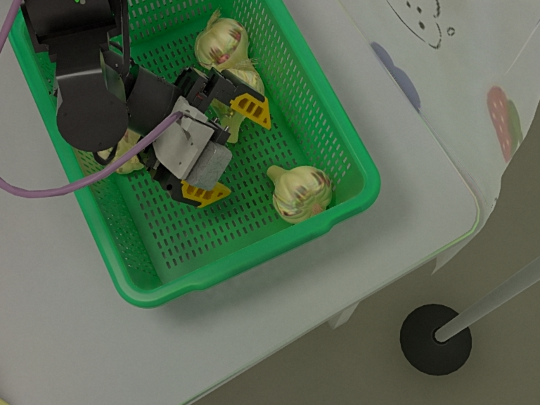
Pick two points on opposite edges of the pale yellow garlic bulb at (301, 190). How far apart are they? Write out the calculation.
True size ~ 6.1 cm
Edges: (272, 197), (331, 184)
Size in pixels = sqrt((331 - 272)**2 + (197 - 184)**2) = 60 px
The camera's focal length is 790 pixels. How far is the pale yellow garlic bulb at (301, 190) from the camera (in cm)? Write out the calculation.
Depth = focal length * true size / size in pixels = 790 * 6.1 / 60 = 80.3 cm
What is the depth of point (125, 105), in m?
0.64
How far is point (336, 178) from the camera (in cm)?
81.1
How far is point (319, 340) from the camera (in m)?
1.55
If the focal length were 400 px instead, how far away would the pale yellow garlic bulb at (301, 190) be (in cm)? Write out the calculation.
Depth = focal length * true size / size in pixels = 400 * 6.1 / 60 = 40.7 cm
